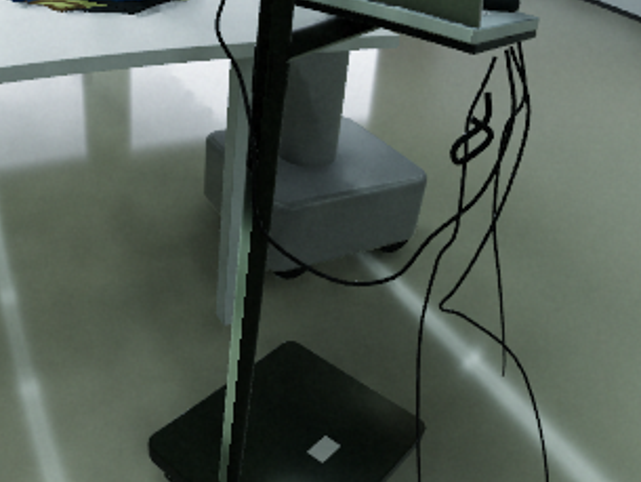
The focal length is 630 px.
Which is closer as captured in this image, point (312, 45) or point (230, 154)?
point (312, 45)

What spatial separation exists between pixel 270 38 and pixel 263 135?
10.5cm

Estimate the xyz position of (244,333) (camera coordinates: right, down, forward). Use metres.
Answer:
(-0.096, 0.120, 0.801)

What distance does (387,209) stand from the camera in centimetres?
170.9

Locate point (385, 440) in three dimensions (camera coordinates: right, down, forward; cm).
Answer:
(12.5, 36.8, 112.1)

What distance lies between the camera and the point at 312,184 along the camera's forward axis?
161.9cm

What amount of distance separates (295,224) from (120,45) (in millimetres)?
773

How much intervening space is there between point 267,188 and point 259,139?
60mm

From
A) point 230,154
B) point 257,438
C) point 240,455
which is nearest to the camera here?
point 240,455

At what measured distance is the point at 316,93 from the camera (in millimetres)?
1582

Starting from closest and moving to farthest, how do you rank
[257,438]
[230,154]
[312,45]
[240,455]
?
[312,45], [240,455], [257,438], [230,154]

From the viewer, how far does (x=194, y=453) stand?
1.034 m

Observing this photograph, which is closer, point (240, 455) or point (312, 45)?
point (312, 45)

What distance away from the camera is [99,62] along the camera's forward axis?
0.816m

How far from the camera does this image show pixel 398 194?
1700 mm

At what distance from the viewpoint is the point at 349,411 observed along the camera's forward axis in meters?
1.172

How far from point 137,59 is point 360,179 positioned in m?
0.909

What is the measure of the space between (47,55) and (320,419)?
78.8cm

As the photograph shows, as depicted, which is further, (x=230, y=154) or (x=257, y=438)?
(x=230, y=154)

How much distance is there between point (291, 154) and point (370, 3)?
1.077 metres

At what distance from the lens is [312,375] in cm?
123.8

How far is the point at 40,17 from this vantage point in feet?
3.156

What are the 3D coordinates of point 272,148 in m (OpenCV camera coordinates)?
(-0.051, -0.099, 0.664)
